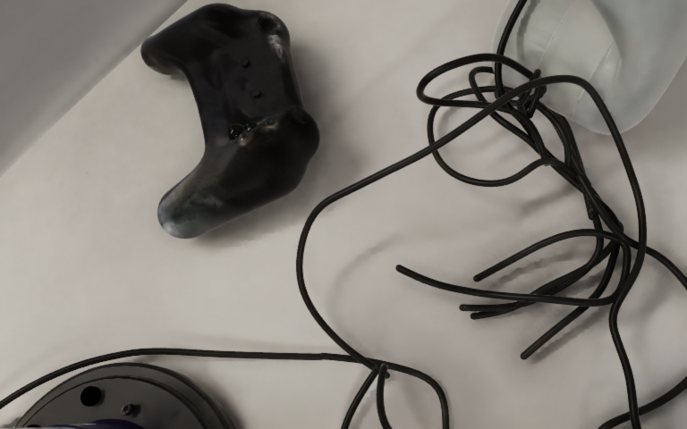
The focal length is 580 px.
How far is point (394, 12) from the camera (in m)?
0.401
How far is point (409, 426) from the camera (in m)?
0.315
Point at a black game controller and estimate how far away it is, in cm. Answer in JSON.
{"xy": [235, 101], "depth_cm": 34.5}
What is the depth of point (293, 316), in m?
0.345
